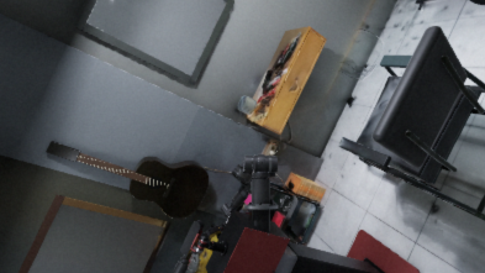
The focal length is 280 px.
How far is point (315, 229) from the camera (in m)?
2.422
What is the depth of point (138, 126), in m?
1.924
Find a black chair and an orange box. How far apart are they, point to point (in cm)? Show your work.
Black chair: at (406, 126), depth ≈ 98.1 cm
Orange box: at (302, 184), depth ≈ 238.0 cm
Gap across the image ≈ 54.7 cm
Depth gap = 238.0 − 98.1 = 139.9 cm
Straight-line distance = √(gap across the image² + depth gap²) = √(54.7² + 139.9²) = 150.2 cm
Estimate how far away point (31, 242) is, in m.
1.792
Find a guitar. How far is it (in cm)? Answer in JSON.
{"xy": [168, 189], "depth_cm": 197.2}
